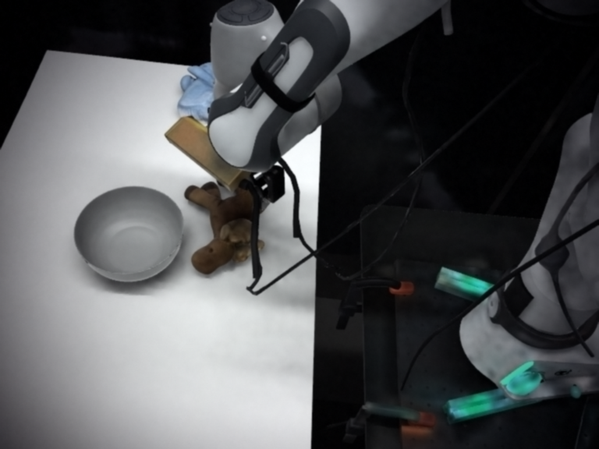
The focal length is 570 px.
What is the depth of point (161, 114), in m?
1.146
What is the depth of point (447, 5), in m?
0.496
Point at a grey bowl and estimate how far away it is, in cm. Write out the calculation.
Location: (137, 237)
Opposite edges: (73, 233), (183, 233)
Span in pixels = 183 - 73 = 110 px
Physical span ≈ 17.1 cm
Depth = focal length · physical span / span in pixels = 570 · 17.1 / 110 = 88.6 cm
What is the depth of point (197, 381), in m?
0.837
